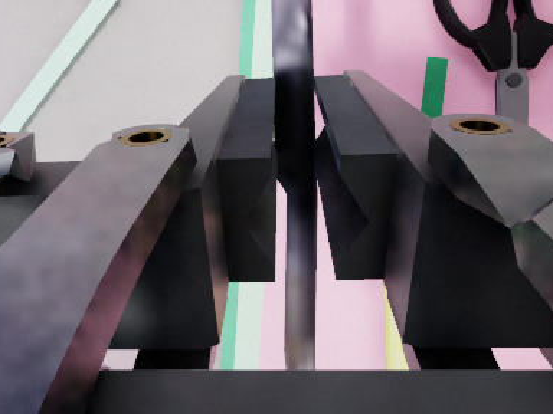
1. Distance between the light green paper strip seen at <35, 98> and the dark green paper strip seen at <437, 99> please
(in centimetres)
17.8 cm
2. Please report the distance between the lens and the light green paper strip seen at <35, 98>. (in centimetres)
19.0 cm
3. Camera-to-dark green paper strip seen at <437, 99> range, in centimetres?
18.3 cm
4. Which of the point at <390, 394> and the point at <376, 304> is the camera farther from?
the point at <376, 304>
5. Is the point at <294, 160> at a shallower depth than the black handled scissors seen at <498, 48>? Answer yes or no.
yes
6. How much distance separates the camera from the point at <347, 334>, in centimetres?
18.5 cm
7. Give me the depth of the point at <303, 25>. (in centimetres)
10.9 cm
